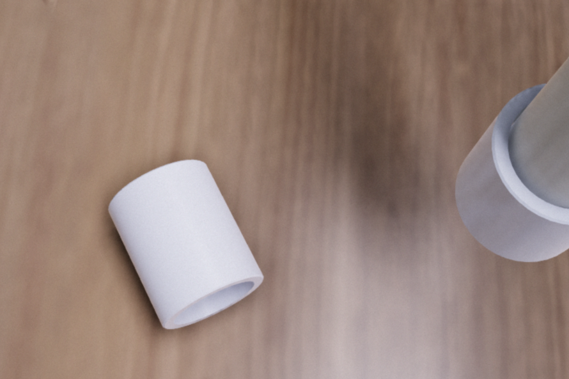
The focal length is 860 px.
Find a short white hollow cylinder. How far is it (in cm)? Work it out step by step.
Position in the image: (181, 203)
Endpoints: (134, 266), (233, 217)
Span in pixels = sqrt((233 - 134)^2 + (266 - 217)^2) = 110 px
Actual span ≈ 3.3 cm
Distance from the camera = focal length * actual span / span in pixels = 860 * 3.3 / 110 = 25.8 cm
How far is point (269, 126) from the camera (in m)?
0.298
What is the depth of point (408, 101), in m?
0.305
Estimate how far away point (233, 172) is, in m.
0.292
